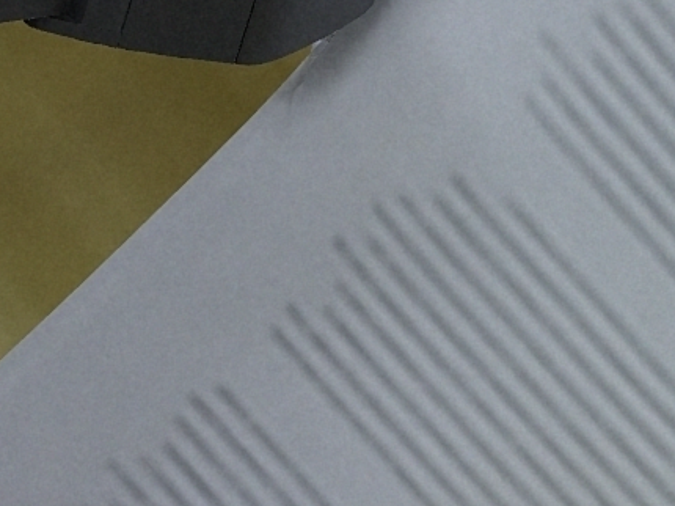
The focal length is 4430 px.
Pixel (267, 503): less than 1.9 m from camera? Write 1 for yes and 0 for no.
1

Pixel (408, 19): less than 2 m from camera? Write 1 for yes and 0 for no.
1

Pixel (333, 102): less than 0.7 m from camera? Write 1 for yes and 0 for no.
0

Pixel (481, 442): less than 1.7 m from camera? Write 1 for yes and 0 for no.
1

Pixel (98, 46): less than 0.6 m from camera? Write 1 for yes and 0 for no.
0

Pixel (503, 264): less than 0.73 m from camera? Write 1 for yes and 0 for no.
0

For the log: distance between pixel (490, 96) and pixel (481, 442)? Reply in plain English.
It's about 0.085 m.

